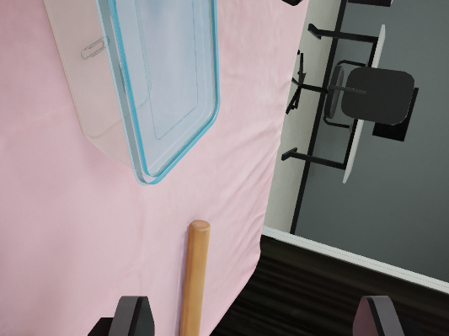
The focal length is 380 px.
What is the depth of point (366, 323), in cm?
10.5
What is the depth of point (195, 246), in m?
0.477
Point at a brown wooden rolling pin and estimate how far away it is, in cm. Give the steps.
Location: (193, 263)
Opposite edges: (184, 277), (205, 279)
Size in the image = sqrt((205 - 184)**2 + (279 - 277)**2) = 21 px
True size ~ 2.8 cm
Distance from the camera = focal length * true size / size in the image = 380 * 2.8 / 21 = 50.7 cm
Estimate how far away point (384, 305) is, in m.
0.103
